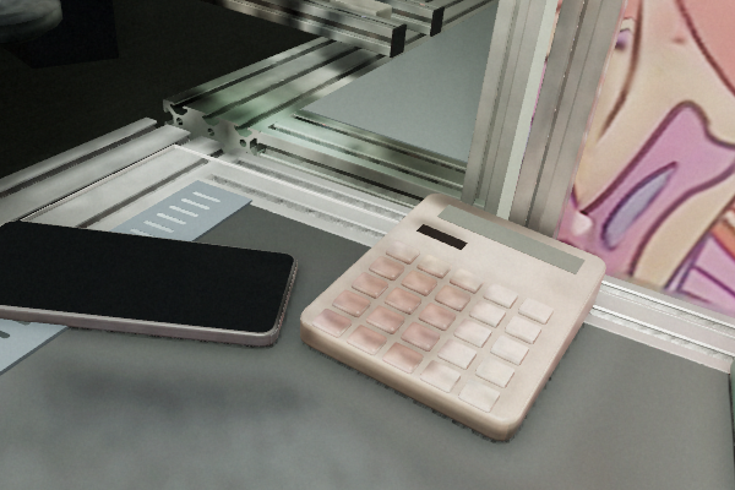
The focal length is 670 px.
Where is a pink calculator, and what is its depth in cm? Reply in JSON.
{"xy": [488, 290], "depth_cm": 35.8}
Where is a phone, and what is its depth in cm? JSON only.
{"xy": [70, 292], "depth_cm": 32.7}
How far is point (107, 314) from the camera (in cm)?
31.9
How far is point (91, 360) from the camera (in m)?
0.307
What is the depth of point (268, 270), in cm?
36.9
